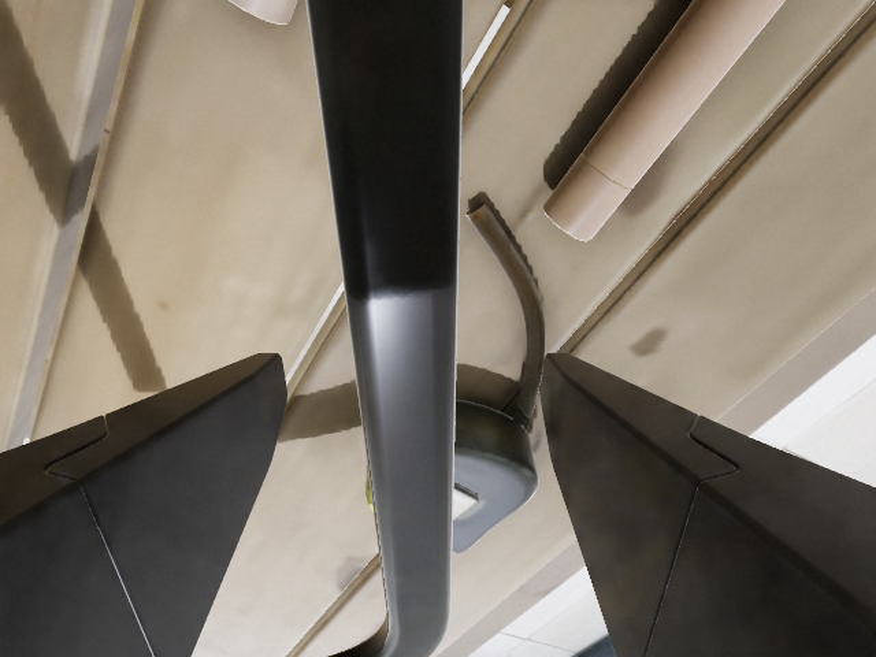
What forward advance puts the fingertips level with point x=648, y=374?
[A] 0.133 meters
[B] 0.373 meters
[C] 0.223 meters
[A]
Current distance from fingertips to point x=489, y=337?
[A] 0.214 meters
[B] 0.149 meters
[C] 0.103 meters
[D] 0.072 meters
[B]
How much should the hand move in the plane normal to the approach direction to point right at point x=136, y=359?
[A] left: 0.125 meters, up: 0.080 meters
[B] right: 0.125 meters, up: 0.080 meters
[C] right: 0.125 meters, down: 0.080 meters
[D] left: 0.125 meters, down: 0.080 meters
[D]
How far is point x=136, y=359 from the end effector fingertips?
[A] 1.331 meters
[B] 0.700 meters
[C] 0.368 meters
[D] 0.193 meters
[D]
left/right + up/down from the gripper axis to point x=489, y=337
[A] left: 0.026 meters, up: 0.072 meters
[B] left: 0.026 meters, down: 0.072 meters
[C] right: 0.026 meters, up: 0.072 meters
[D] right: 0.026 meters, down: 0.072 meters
[D]
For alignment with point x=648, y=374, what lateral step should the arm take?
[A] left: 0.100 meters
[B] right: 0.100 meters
[B]
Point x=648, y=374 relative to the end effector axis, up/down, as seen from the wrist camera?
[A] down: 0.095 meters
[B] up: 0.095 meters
[A]
